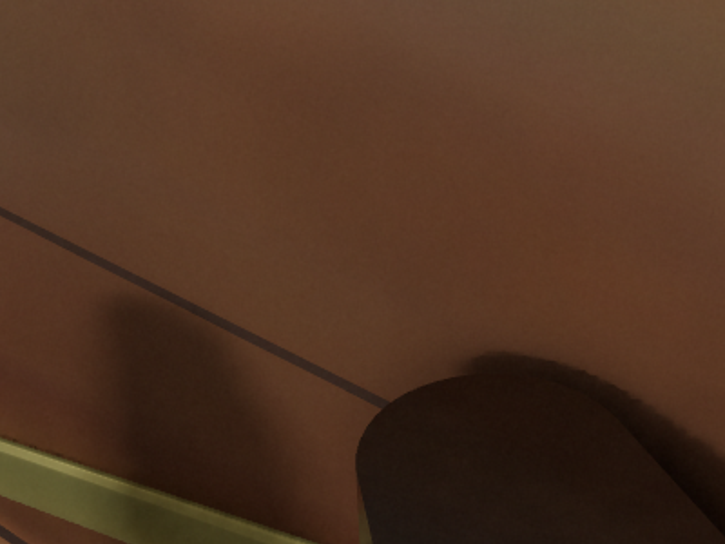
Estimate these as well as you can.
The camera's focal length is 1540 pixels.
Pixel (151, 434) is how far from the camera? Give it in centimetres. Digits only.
17.4
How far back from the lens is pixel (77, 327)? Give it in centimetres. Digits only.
17.5
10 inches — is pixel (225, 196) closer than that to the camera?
yes
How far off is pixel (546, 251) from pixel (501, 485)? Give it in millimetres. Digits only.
21
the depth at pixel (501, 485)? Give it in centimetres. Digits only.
11.1
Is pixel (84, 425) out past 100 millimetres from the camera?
yes
